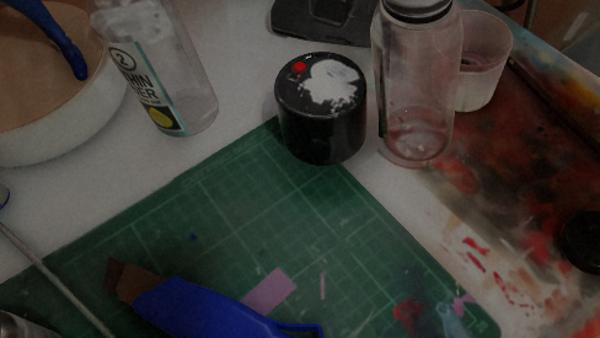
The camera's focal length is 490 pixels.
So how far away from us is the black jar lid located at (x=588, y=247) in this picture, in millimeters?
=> Its depth is about 277 mm.
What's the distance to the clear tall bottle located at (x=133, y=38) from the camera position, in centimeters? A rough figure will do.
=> Roughly 30 cm from the viewpoint.
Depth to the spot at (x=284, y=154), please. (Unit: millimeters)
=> It's roughly 358 mm from the lens.
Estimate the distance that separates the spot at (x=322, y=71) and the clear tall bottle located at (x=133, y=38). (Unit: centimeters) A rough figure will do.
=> Looks like 11 cm.
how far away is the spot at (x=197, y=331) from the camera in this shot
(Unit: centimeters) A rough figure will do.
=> Estimated at 29 cm.
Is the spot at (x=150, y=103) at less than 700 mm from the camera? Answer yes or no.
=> yes
